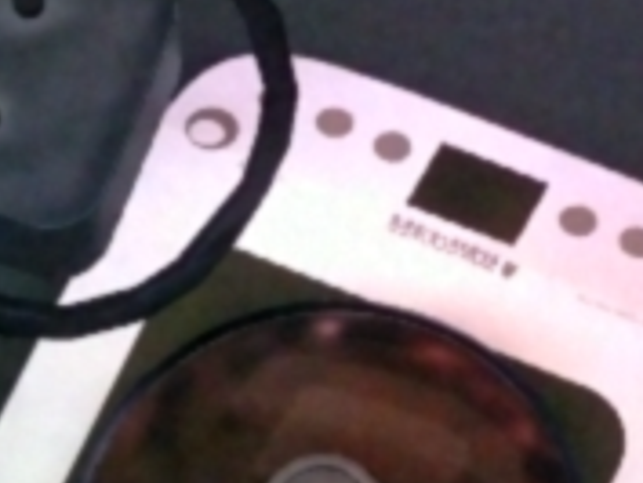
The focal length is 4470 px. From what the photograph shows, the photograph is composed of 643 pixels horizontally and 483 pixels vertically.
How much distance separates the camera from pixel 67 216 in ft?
2.234

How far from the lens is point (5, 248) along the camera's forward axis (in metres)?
0.695

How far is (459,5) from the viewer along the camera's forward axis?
1.078 metres

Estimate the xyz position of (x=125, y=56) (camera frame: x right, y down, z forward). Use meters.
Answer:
(-0.030, -0.029, 0.690)

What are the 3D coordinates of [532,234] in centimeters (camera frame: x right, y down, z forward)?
(4.8, -0.2, 102.1)

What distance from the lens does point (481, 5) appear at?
107.7 cm

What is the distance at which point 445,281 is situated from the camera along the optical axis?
101.5 centimetres

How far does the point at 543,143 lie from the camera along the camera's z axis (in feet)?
3.487

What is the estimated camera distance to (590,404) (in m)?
1.001

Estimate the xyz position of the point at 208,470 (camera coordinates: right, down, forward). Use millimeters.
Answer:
(-25, 50, 987)

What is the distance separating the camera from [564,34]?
3.520ft

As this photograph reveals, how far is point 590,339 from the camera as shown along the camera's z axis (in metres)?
1.007
